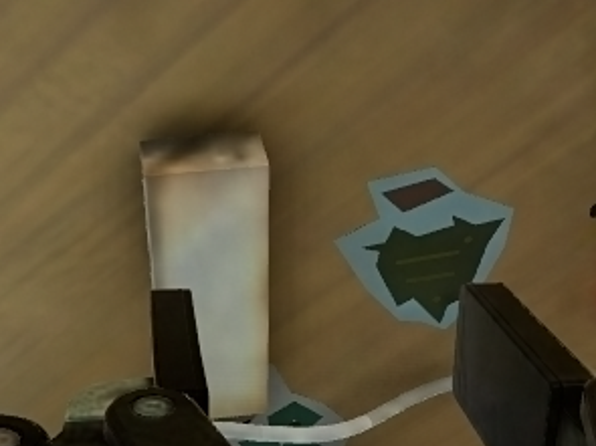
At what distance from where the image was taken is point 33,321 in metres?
0.23

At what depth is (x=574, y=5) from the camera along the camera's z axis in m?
0.21

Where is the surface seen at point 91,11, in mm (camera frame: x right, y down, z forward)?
(-41, -42, 191)

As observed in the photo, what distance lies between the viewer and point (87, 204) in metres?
0.22

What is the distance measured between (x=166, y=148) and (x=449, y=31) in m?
0.06

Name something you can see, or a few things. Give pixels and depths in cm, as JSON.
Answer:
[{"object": "white cable", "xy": [243, 432], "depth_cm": 21.9}]

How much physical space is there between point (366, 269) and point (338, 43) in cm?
6.3

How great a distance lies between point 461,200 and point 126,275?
81mm

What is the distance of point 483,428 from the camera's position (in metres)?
0.16

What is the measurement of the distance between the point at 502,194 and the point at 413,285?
3.2cm

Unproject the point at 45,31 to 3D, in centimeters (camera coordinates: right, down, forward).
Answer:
(-5.0, -3.8, 19.2)

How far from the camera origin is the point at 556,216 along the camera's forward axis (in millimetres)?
246

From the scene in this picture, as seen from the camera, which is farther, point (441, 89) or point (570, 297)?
point (570, 297)

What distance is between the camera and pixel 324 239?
237 mm

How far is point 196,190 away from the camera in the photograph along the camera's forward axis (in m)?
0.20

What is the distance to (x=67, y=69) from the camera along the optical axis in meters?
0.20
